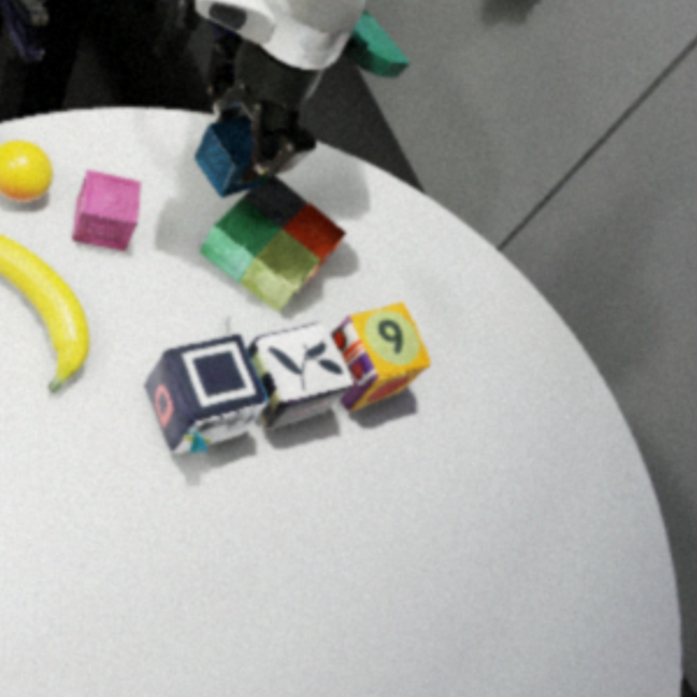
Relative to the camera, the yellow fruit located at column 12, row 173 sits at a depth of 101 centimeters.
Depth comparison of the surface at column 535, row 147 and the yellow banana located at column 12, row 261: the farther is the surface at column 535, row 147.
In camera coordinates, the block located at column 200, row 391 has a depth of 94 centimeters.
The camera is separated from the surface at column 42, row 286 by 98 centimeters.
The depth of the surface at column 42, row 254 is 104 centimeters.
